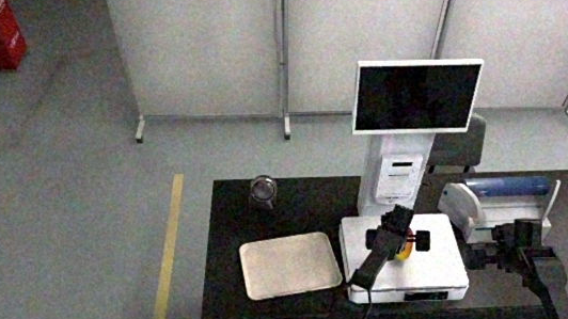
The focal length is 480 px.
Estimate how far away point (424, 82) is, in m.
1.328
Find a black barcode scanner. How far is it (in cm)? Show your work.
Position in the image: (268, 186)
Endpoints: (249, 193), (276, 193)
Size in pixels = 276 - 249 = 27 px
Real size ~ 9.5 cm
Distance = focal length * real size / size in pixels = 480 * 9.5 / 27 = 168.9 cm
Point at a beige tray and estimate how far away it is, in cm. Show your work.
Position in the image: (312, 266)
Endpoints: (243, 273), (335, 257)
Size in pixels = sqrt((335 - 243)**2 + (273 - 257)**2) = 93 px
Real size ~ 31.4 cm
Distance = focal length * real size / size in pixels = 480 * 31.4 / 93 = 162.1 cm
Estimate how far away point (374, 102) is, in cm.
135.9
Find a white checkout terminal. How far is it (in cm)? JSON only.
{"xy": [398, 124], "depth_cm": 140.5}
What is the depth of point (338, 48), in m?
3.020
